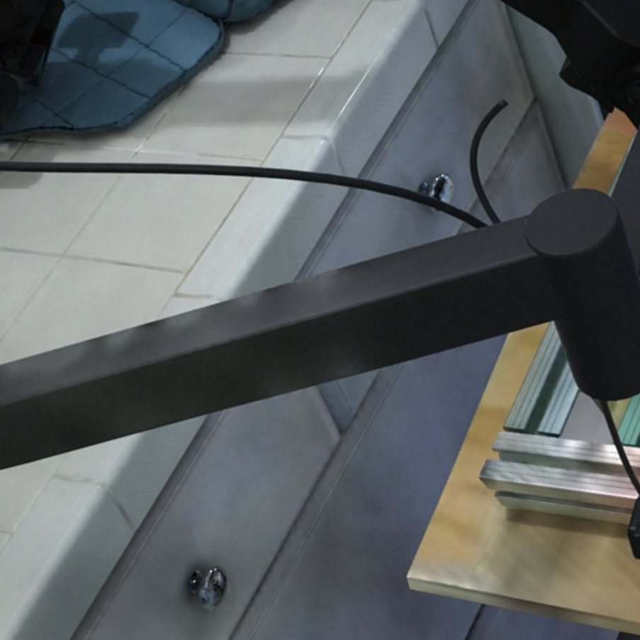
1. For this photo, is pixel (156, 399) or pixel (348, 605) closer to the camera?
pixel (156, 399)
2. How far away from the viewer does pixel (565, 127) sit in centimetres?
153
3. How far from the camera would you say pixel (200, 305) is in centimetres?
115
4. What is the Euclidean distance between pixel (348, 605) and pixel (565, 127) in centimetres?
47
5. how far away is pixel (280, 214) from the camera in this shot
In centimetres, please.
119
